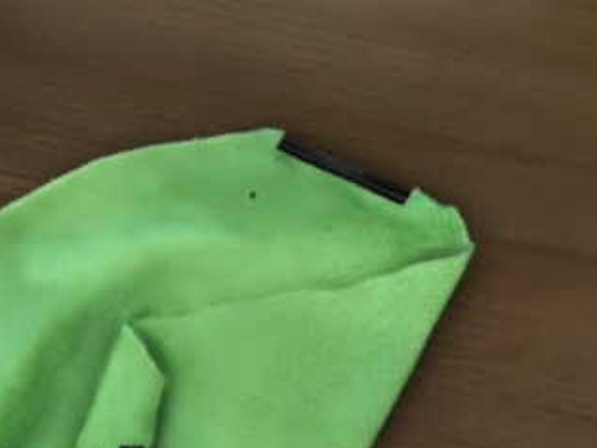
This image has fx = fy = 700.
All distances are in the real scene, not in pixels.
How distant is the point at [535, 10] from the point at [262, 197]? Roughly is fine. around 5 inches
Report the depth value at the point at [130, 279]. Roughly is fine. around 9 inches
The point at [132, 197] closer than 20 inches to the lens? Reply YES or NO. YES
